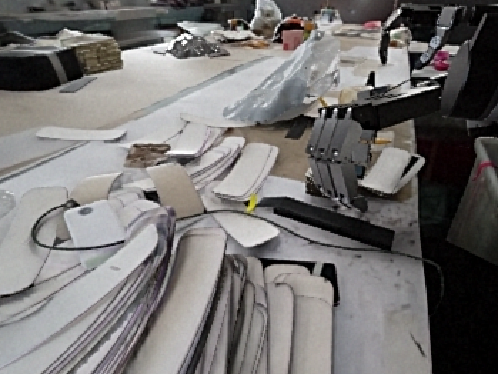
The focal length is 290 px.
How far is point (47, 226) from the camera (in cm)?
50.1
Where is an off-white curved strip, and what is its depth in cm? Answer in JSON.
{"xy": [17, 263], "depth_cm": 43.2}
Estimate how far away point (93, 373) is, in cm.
26.6
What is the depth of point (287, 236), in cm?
52.9
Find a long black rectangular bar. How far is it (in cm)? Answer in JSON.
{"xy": [361, 224], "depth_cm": 53.1}
